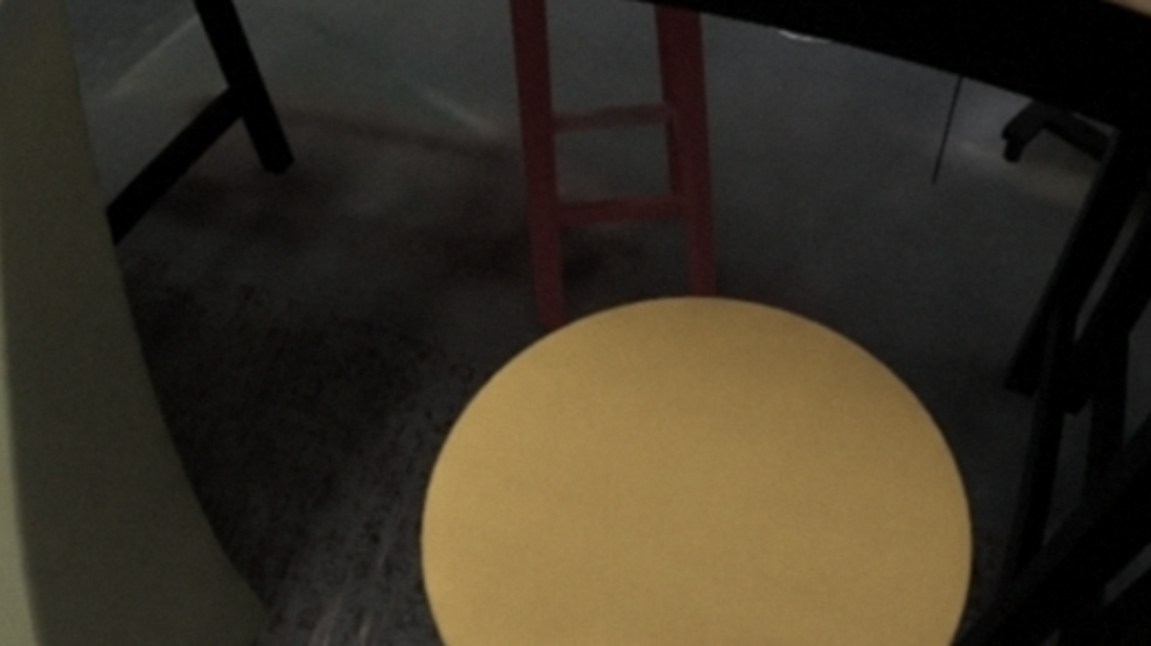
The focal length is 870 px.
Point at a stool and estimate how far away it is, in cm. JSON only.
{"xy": [532, 76], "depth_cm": 98.4}
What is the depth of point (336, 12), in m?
2.006
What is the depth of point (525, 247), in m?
1.455
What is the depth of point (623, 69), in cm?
172.6
